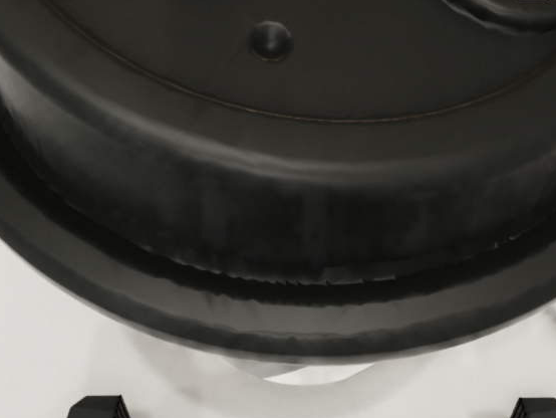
depth of the spot at pixel x=526, y=344
Use a full sentence.
=> By my estimate, the spot at pixel x=526, y=344 is 5.5 inches from the camera.
For my depth test, please say which of the spot at pixel x=84, y=210 and the spot at pixel x=509, y=364 is the farther object. Use a full sentence.
=> Between the spot at pixel x=509, y=364 and the spot at pixel x=84, y=210, the one that lies farther from the camera is the spot at pixel x=509, y=364.
Is the spot at pixel x=112, y=398 out past 3 inches from the camera?
=> yes
What's the z-distance of the spot at pixel x=228, y=364 from the camera? Use a full sentence.
=> The z-distance from the camera to the spot at pixel x=228, y=364 is 5.5 inches.
Checking: how far is the spot at pixel x=190, y=379 from my camera right now? Use a full sentence.
=> The estimated depth of the spot at pixel x=190, y=379 from the camera is 5.5 inches.
What's the straight distance from the spot at pixel x=190, y=379 over to the spot at pixel x=526, y=344? Use a full sentence.
=> Taking depth into account, the spot at pixel x=190, y=379 and the spot at pixel x=526, y=344 are 3.2 inches apart.
How far is it from the spot at pixel x=84, y=210 over to the spot at pixel x=228, y=364? Use a full sentence.
=> distance from the spot at pixel x=84, y=210 to the spot at pixel x=228, y=364 is roughly 3.6 inches
Estimate the camera's range to the spot at pixel x=58, y=105. Use a full sentence.
=> The distance between the lens and the spot at pixel x=58, y=105 is 1.8 inches.
